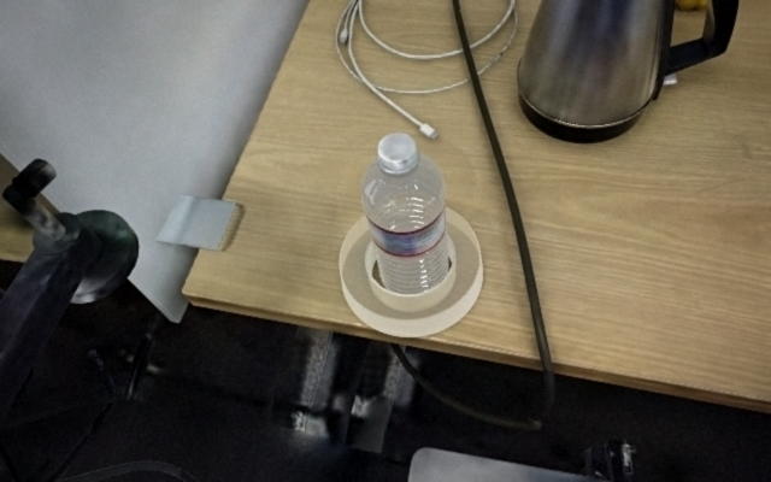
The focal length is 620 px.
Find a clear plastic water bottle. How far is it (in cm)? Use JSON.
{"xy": [422, 223], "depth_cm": 45.1}
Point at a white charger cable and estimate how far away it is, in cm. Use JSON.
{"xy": [427, 131], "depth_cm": 66.7}
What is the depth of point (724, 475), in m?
1.163
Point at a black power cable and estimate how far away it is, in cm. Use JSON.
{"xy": [540, 334], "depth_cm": 52.3}
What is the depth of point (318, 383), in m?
1.339
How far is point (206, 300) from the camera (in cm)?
60.5
